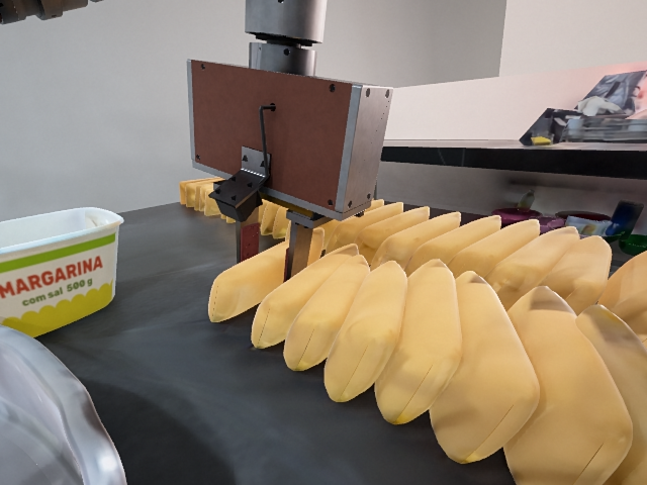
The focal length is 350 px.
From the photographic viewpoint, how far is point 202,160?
0.954 ft

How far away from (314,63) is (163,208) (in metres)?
0.549

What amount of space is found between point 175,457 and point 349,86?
0.213 m

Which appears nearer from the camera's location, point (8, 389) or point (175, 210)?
point (8, 389)

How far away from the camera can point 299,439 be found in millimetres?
179

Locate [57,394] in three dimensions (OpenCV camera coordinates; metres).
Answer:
(-0.106, 0.061, 0.142)

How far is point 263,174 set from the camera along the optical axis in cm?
25.5

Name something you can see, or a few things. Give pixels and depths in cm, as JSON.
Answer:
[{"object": "elongated pastry", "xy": [438, 325], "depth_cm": 18.3}]

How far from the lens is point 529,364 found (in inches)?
6.17

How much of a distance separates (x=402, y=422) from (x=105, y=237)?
10.58 inches

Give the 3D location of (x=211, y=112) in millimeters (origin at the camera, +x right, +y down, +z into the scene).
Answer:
(-84, -98, 268)

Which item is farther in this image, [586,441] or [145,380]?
[145,380]

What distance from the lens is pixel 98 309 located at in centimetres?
31.4

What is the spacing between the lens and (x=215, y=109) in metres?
0.265

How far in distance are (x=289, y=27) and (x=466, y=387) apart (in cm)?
21.8

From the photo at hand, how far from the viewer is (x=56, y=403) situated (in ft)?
0.457

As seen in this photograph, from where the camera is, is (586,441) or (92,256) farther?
(92,256)

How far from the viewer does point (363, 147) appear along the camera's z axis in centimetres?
22.1
